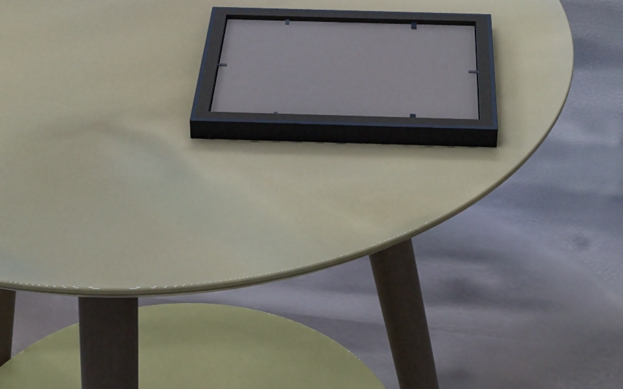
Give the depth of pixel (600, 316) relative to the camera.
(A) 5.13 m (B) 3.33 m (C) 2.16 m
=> C
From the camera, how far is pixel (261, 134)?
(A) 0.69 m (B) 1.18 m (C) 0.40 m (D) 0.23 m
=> B
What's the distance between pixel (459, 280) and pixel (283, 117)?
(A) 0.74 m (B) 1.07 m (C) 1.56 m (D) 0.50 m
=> B
